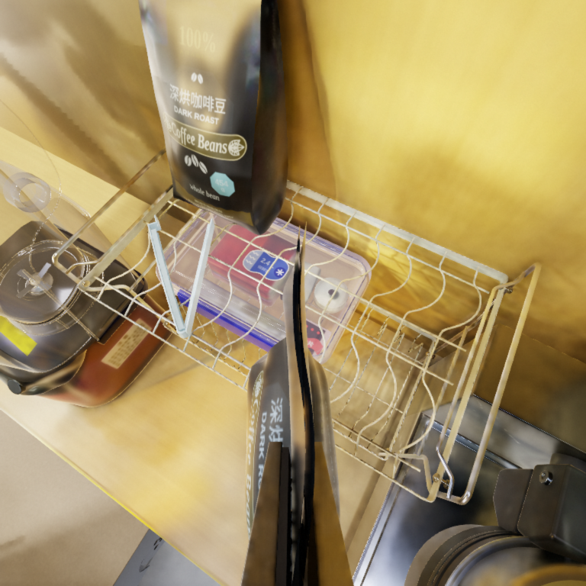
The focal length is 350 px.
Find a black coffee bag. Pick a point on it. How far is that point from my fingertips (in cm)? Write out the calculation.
Where the fingertips would meet: at (295, 479), depth ~ 10.6 cm
Black coffee bag: at (195, 49), depth ~ 27.6 cm
Ahead = object depth - fingertip depth = 27.6 - 10.6 = 17.0 cm
Right of the fingertips ~ -7.9 cm
Down from the fingertips ~ -25.2 cm
Total distance = sqrt(ahead**2 + right**2 + down**2) = sqrt(17.0**2 + (-7.9)**2 + (-25.2)**2) = 31.4 cm
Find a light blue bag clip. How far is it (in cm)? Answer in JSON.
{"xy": [154, 236], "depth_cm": 37.9}
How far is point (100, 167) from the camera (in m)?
0.74
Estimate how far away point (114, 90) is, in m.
0.47
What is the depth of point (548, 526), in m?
0.28
